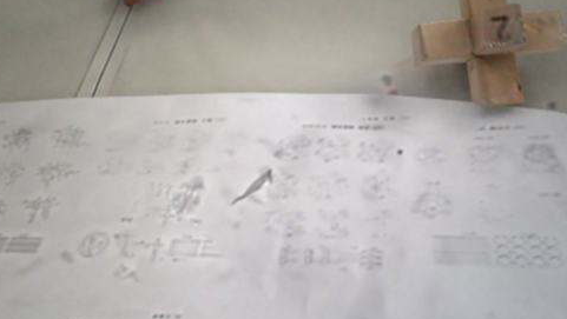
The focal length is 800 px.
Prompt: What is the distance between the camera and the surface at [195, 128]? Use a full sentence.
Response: From the lens, the surface at [195, 128] is about 16.4 in away.

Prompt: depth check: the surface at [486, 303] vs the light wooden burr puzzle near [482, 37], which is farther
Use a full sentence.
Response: Comparing the light wooden burr puzzle near [482, 37] and the surface at [486, 303], the more distant object is the light wooden burr puzzle near [482, 37].

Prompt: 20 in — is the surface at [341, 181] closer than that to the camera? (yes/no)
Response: Yes

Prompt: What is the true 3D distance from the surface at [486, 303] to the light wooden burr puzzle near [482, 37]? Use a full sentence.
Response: The distance of the surface at [486, 303] from the light wooden burr puzzle near [482, 37] is about 5.0 in.

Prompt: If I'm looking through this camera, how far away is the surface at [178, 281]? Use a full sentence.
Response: The camera sees the surface at [178, 281] at a depth of 13.6 in.

